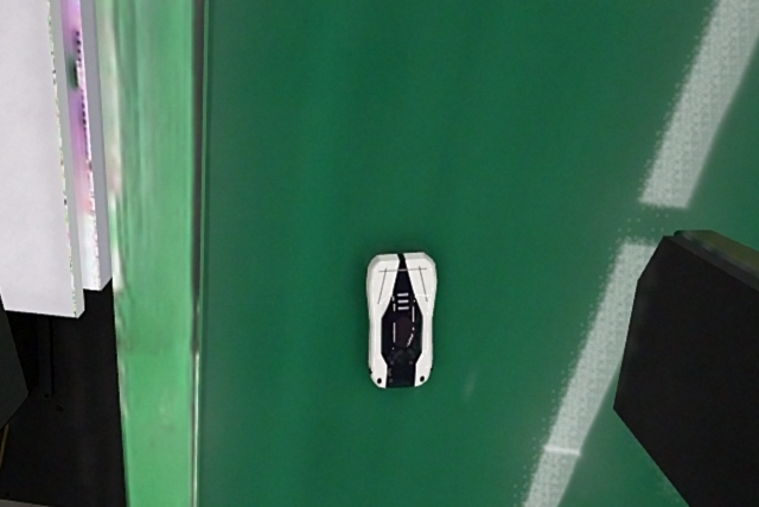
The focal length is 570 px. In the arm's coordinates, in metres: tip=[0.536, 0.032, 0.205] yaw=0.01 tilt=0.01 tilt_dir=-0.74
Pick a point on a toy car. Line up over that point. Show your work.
Toy car: at (409, 287)
Where the gripper would land: (316, 119)
Gap right in the image ≈ 0.044 m
Gap up in the image ≈ -0.072 m
Image right, in the arm's axes = (cos(yaw), sin(yaw)) = (cos(0.01), sin(0.01)) = (1.000, 0.010)
Image up, in the arm's axes = (-sin(yaw), cos(yaw)) = (-0.010, 1.000)
Move = gap right × image right + gap up × image up = 0.044 × (1.000, 0.010) + (-0.072) × (-0.010, 1.000) = (0.045, -0.072) m
Goal = tip + move = (0.536, 0.032) + (0.045, -0.072) = (0.581, -0.040) m
Distance to move = √(0.045² + (-0.072)²) = 0.085 m
Lined up to begin with (within 0.02 m)? 0.085 ≥ 0.02, so no
